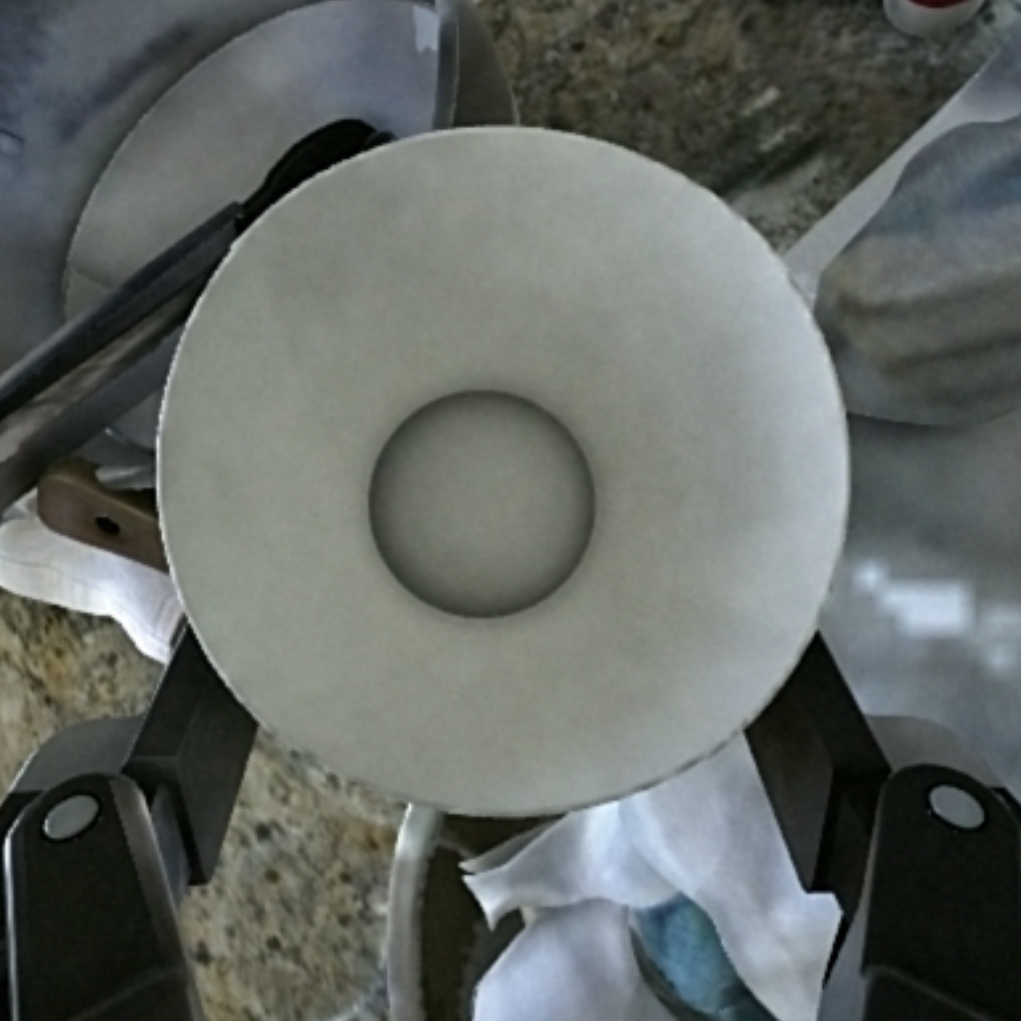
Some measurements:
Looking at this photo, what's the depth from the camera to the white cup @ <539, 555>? Its depth is about 19 centimetres.
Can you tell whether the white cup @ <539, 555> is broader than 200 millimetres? No.
